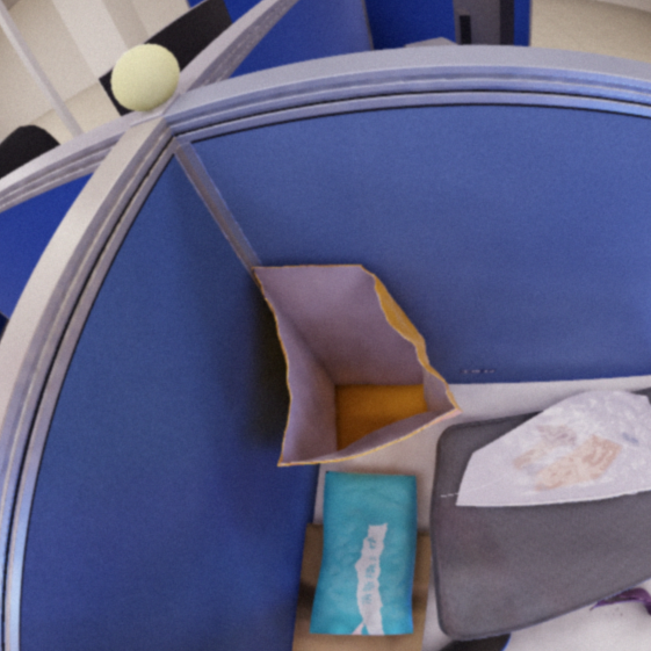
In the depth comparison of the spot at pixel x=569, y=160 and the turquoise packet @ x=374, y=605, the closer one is the spot at pixel x=569, y=160.
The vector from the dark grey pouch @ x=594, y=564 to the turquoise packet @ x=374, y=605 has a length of 0.26 m.
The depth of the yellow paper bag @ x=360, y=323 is 0.39 m.
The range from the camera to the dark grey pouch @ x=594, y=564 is 0.29 m.
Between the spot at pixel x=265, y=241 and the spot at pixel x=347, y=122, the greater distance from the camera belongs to the spot at pixel x=265, y=241.
